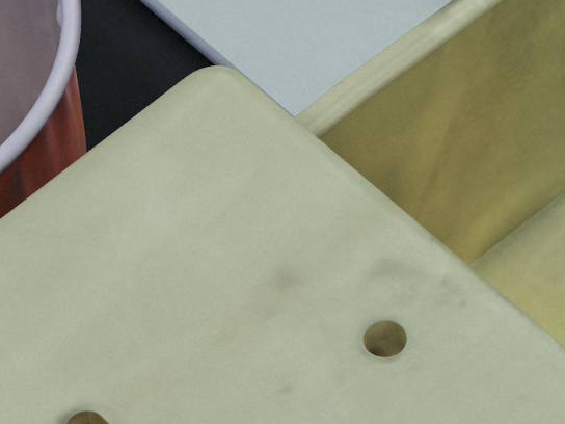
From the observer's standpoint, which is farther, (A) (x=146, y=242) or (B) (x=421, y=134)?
(B) (x=421, y=134)

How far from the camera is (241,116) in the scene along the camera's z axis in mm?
561

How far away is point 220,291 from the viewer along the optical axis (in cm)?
53.8

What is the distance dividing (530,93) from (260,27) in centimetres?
10.8

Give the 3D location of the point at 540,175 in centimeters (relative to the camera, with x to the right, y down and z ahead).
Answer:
(6.1, -0.9, 65.2)

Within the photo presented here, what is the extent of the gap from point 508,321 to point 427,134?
0.280 feet

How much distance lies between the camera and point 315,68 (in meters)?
0.701

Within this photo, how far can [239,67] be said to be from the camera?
2.308 feet

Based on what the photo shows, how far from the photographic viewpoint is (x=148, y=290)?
1.772 feet

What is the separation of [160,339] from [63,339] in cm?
1.9

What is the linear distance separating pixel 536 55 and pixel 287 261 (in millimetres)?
102

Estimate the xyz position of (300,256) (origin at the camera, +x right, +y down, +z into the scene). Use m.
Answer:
(0.004, 0.009, 0.541)

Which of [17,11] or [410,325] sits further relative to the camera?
[17,11]

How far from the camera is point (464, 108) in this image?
0.607m

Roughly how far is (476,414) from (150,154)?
0.296 feet

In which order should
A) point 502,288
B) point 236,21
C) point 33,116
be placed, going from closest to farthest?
point 33,116 < point 502,288 < point 236,21

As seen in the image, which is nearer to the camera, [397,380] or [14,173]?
[397,380]

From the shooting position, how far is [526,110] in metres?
0.627

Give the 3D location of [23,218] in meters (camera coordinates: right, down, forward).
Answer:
(-0.052, 0.001, 0.553)

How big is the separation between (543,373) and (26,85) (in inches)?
7.04

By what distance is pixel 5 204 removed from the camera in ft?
1.893

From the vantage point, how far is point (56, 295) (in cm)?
54.2

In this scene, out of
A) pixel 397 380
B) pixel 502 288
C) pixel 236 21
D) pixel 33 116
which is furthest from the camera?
pixel 236 21
